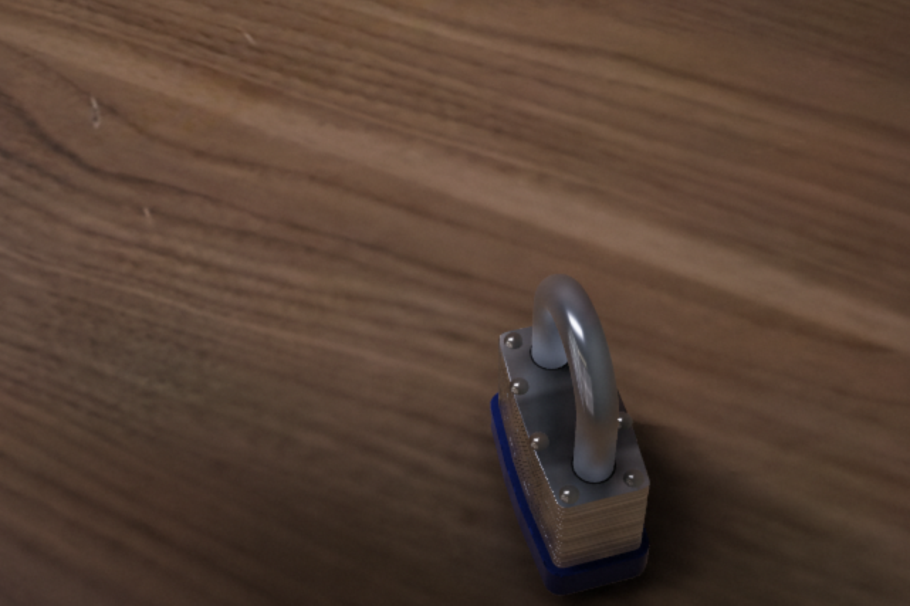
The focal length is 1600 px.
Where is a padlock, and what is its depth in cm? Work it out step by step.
Location: (595, 498)
Opposite edges: (532, 323), (606, 584)
Size in the image = sqrt((606 - 532)^2 + (584 - 323)^2) = 271 px
Actual size ≈ 6.3 cm
Distance from the camera = focal length * actual size / size in the image = 1600 * 6.3 / 271 = 37.2 cm
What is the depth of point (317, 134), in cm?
46.7
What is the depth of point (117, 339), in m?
0.422
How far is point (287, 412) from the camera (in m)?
0.406
